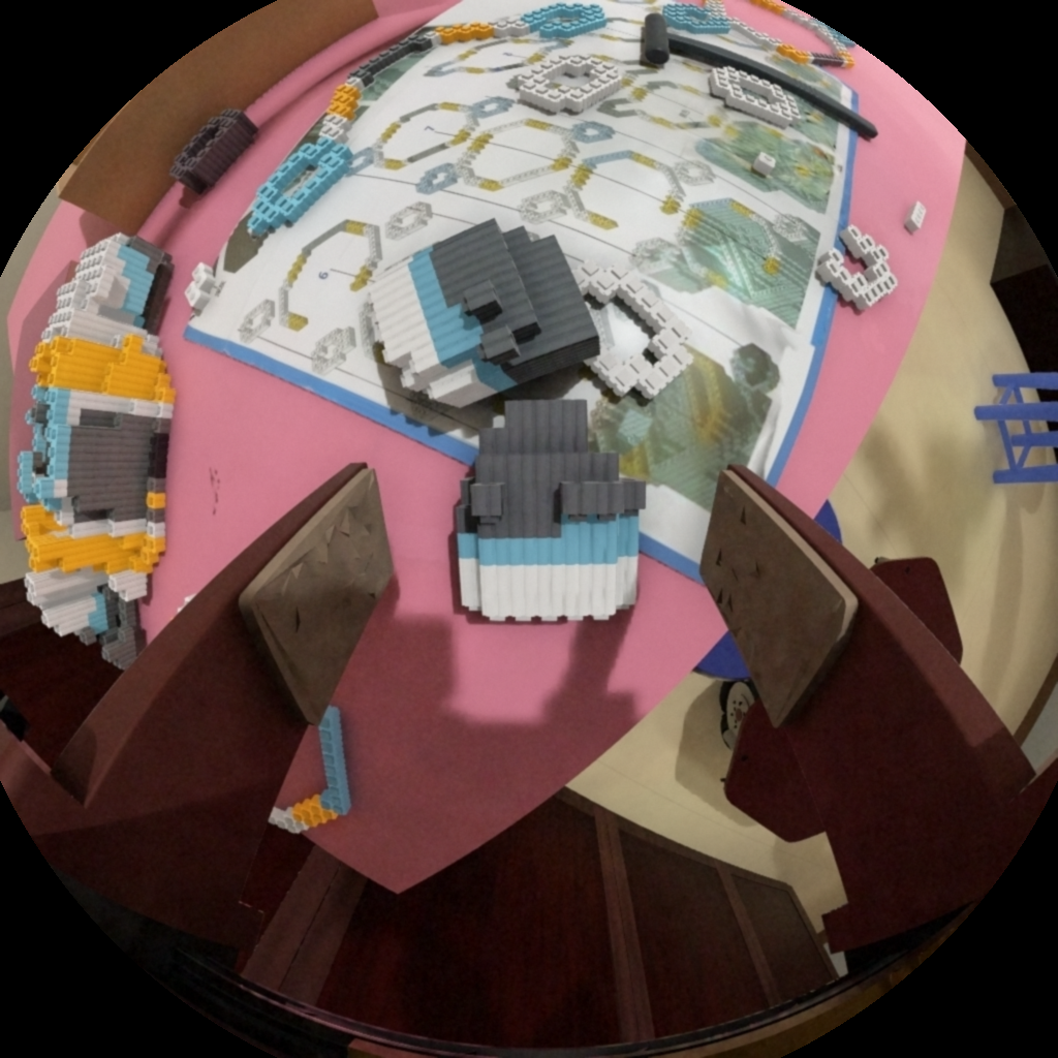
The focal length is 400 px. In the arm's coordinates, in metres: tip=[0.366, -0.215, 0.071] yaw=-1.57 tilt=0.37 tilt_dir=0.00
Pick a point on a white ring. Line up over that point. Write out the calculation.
White ring: at (648, 304)
Where the gripper would land: (547, 517)
Offset right in the image ≈ 0.027 m
Offset up in the image ≈ 0.056 m
Image right, in the arm's axes = (cos(yaw), sin(yaw)) = (cos(-1.57), sin(-1.57)) = (0.001, -1.000)
Image up, in the arm's axes = (-sin(yaw), cos(yaw)) = (1.000, 0.001)
Move = offset right × image right + offset up × image up = 0.027 × (0.001, -1.000) + 0.056 × (1.000, 0.001) = (0.056, -0.027) m
New position = tip + move = (0.366, -0.215) + (0.056, -0.027) = (0.422, -0.242) m
Length of the move = √(0.056² + (-0.027)²) = 0.062 m
Lined up already (within 0.02 m)? 0.062 ≥ 0.02, so no
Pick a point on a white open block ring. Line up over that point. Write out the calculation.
White open block ring: at (884, 284)
Where the gripper would land: (547, 517)
Offset right in the image ≈ 0.128 m
Offset up in the image ≈ 0.087 m
Image right, in the arm's axes = (cos(yaw), sin(yaw)) = (cos(-1.57), sin(-1.57)) = (0.001, -1.000)
Image up, in the arm's axes = (-sin(yaw), cos(yaw)) = (1.000, 0.001)
Move = offset right × image right + offset up × image up = 0.128 × (0.001, -1.000) + 0.087 × (1.000, 0.001) = (0.087, -0.128) m
New position = tip + move = (0.366, -0.215) + (0.087, -0.128) = (0.453, -0.343) m
Length of the move = √(0.087² + (-0.128)²) = 0.155 m
Lined up already (within 0.02 m)? 0.155 ≥ 0.02, so no
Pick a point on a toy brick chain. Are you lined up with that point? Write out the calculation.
Toy brick chain: at (336, 159)
Where the gripper would land: (547, 517)
Offset right in the image ≈ -0.072 m
Offset up in the image ≈ 0.124 m
Image right, in the arm's axes = (cos(yaw), sin(yaw)) = (cos(-1.57), sin(-1.57)) = (0.001, -1.000)
Image up, in the arm's axes = (-sin(yaw), cos(yaw)) = (1.000, 0.001)
Move = offset right × image right + offset up × image up = -0.072 × (0.001, -1.000) + 0.124 × (1.000, 0.001) = (0.124, 0.072) m
New position = tip + move = (0.366, -0.215) + (0.124, 0.072) = (0.490, -0.143) m
Length of the move = √(0.124² + 0.072²) = 0.143 m
Lined up (within 0.02 m)? 0.143 ≥ 0.02, so no
